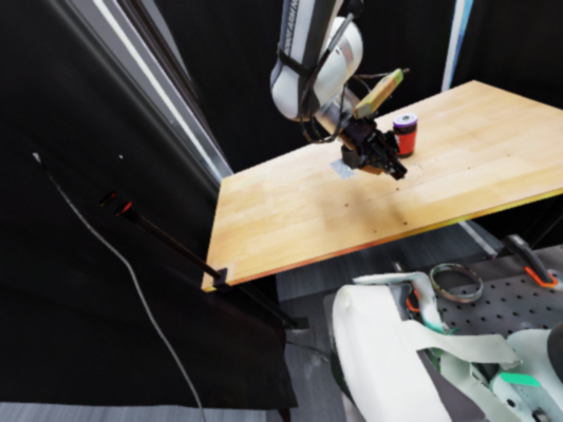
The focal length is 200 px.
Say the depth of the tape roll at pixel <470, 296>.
38.3 centimeters.

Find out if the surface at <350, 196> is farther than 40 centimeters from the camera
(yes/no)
yes

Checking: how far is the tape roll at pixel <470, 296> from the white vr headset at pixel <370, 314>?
The distance is about 26.9 centimeters.

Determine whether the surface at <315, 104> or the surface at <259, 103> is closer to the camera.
The surface at <315, 104>, it seems.

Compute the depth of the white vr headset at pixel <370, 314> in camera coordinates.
The camera is 26.7 centimeters from the white vr headset at pixel <370, 314>.

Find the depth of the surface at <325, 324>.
Around 123.1 centimeters.

